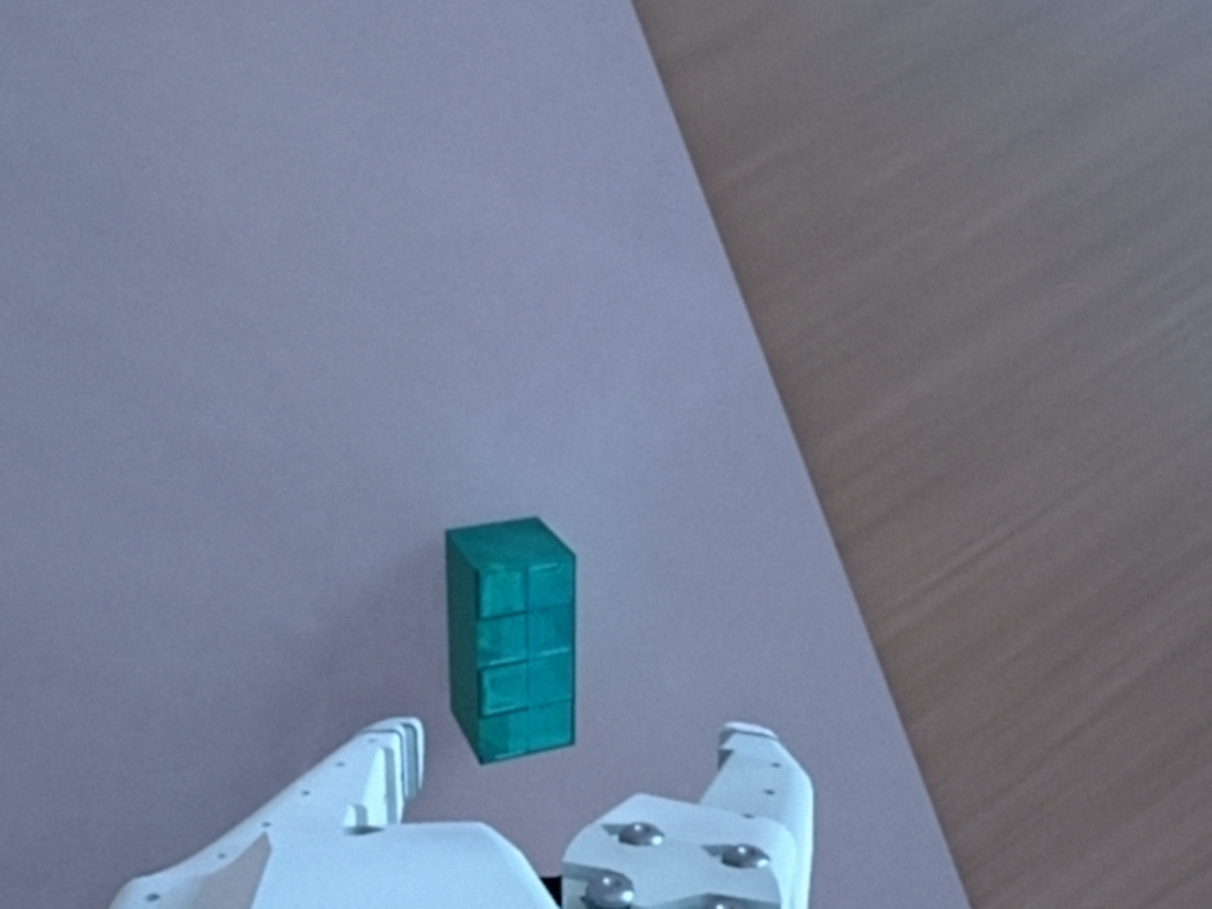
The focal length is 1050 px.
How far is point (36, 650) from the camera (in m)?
0.188
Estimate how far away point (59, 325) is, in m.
0.175
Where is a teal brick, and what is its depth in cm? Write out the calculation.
Pixel: (496, 629)
Opposite edges: (509, 520), (516, 758)
Size in pixels = √((516 − 509)² + (758 − 520)²) = 238 px
Real size ≈ 4.5 cm
Depth = focal length × real size / size in pixels = 1050 × 4.5 / 238 = 19.9 cm
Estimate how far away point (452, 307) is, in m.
0.196
